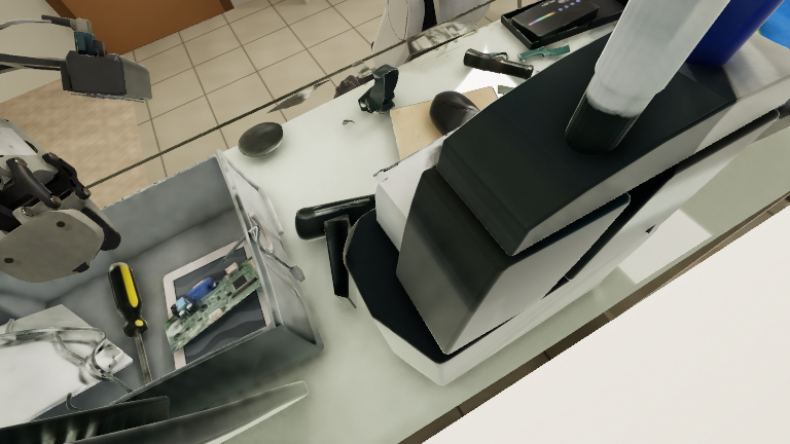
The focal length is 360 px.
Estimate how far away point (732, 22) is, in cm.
11.9
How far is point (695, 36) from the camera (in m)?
0.087
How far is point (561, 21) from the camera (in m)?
0.565
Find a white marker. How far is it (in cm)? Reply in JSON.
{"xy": [595, 122], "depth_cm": 11.4}
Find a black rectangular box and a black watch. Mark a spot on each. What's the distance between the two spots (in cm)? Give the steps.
Black rectangular box: at (555, 13), depth ≈ 57.7 cm
Black watch: at (382, 76), depth ≈ 49.0 cm
Offset across the image ≈ 30.9 cm
Depth offset = 57.7 − 49.0 = 8.7 cm
Straight-line distance = √(offset across the image² + depth offset²) = √(30.9² + 8.7²) = 32.1 cm
